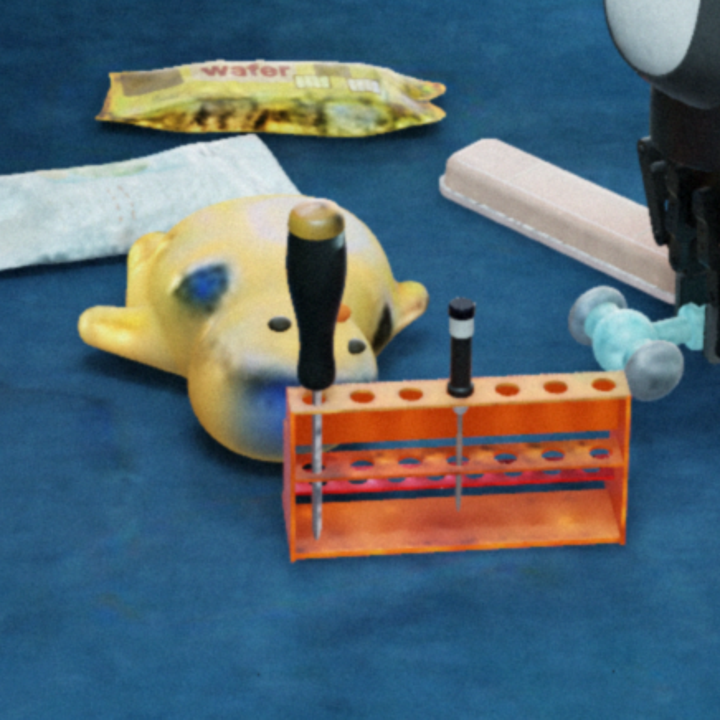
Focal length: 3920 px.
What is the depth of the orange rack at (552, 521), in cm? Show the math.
Real size ~ 17.8 cm
Opposite edges: (284, 474), (628, 456)
Size in pixels = sqrt((628 - 284)**2 + (474 - 456)**2) = 344 px
Depth = focal length * real size / size in pixels = 3920 * 17.8 / 344 = 202.8 cm
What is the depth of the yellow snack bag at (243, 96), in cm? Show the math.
Real size ~ 20.0 cm
Opposite edges: (109, 92), (430, 102)
Size in pixels = sqrt((430 - 109)**2 + (102 - 92)**2) = 321 px
Depth = focal length * real size / size in pixels = 3920 * 20.0 / 321 = 244.2 cm
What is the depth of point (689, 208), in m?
2.090
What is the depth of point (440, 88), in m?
2.432
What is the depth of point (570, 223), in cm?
227.3
